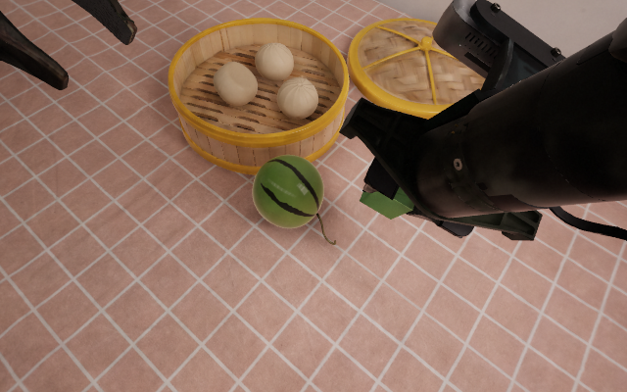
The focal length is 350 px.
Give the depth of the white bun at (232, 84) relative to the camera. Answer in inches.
16.0

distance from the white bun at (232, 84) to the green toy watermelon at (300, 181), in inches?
6.4

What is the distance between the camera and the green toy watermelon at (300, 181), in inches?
13.0

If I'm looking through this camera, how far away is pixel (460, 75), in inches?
19.6

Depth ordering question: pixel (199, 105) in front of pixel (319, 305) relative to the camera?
no

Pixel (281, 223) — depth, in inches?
13.6

